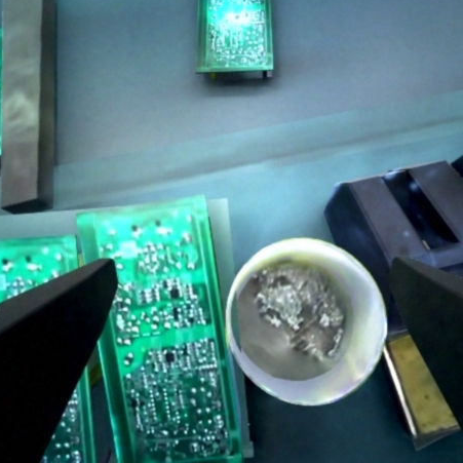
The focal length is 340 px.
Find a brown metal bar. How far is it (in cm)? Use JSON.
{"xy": [27, 74], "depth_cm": 36.5}
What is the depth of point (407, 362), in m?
0.25
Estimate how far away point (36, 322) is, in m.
0.07
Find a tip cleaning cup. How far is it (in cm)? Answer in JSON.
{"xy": [324, 301], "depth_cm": 27.1}
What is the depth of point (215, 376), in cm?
22.1
